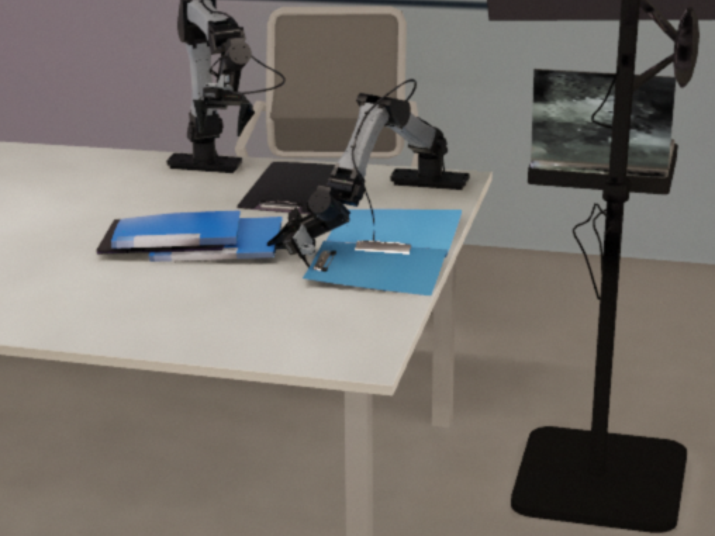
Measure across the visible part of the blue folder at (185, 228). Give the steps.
True size ≈ 30.8 cm
Edges: (114, 231), (238, 227)
Size in the image = √((238 − 114)² + (231 − 227)²) = 124 px
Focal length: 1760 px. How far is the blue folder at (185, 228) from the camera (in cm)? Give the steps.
Distance = focal length × true size ÷ size in the image = 1760 × 30.8 ÷ 124 = 437.2 cm
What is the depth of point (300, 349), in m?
3.841
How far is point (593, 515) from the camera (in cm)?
446.4
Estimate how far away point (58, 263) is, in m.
4.296
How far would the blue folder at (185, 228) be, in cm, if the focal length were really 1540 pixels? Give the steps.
Distance = focal length × true size ÷ size in the image = 1540 × 30.8 ÷ 124 = 382.5 cm
